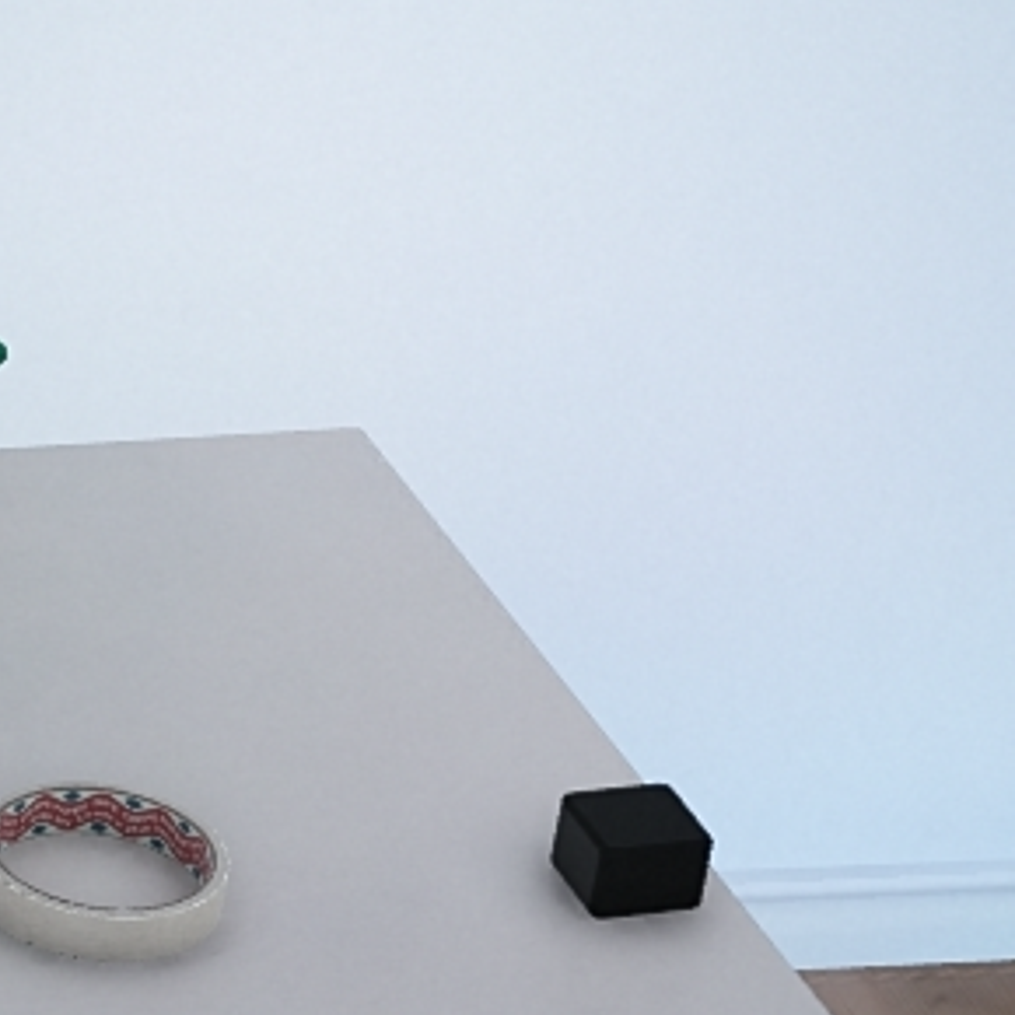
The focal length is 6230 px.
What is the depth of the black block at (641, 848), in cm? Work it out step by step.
Real size: about 6.2 cm
Edge pixels: (550, 859), (713, 841)
Apparent size = sqrt((713 - 550)^2 + (859 - 841)^2) = 164 px
Distance = focal length * real size / apparent size = 6230 * 6.2 / 164 = 235.5 cm
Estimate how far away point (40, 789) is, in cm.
224.0
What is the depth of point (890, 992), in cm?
363.9
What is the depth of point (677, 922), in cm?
225.3
